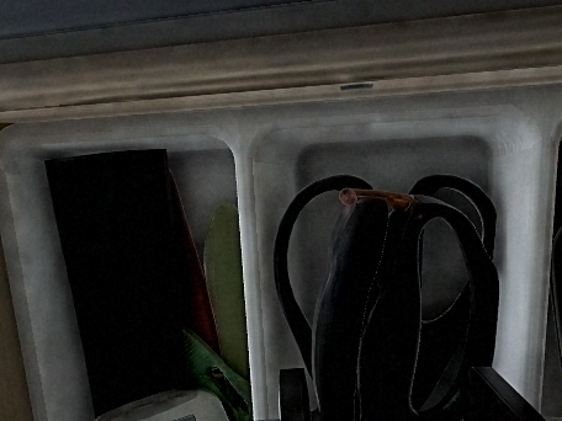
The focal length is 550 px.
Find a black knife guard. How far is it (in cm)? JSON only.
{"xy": [100, 244], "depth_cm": 22.7}
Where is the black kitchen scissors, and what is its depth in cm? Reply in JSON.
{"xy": [393, 362], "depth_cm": 20.2}
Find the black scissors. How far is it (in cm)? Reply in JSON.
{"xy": [285, 297], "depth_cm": 20.2}
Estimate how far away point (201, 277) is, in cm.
24.3
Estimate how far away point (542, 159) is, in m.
0.16
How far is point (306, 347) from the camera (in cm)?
21.1
